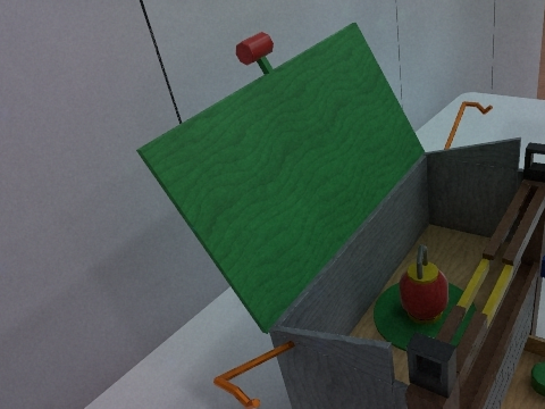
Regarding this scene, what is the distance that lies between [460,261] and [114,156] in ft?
1.012

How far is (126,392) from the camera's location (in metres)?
0.493

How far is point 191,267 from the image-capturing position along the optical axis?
0.543 meters

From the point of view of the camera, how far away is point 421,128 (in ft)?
2.730

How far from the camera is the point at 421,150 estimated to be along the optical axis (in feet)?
1.307

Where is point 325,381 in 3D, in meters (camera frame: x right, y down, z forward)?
(0.029, 0.095, 0.265)

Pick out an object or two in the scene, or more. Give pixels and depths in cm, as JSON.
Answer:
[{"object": "wooden structure", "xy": [303, 180], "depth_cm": 31.1}, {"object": "lantern", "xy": [425, 305], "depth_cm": 32.0}]

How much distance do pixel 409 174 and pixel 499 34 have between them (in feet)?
2.770

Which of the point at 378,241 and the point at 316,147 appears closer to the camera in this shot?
the point at 316,147

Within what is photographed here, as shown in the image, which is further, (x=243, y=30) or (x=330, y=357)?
(x=243, y=30)

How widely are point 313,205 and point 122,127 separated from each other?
0.217 m

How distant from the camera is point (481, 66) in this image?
1.006 m

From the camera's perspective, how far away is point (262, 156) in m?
0.295

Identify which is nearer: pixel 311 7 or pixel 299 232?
pixel 299 232

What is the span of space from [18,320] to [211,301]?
20.9 centimetres

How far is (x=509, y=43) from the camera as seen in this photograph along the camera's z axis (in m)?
1.110

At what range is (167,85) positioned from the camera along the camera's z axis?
0.468 metres

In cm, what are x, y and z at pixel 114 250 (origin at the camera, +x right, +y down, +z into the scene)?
(-14.7, 4.3, 47.0)
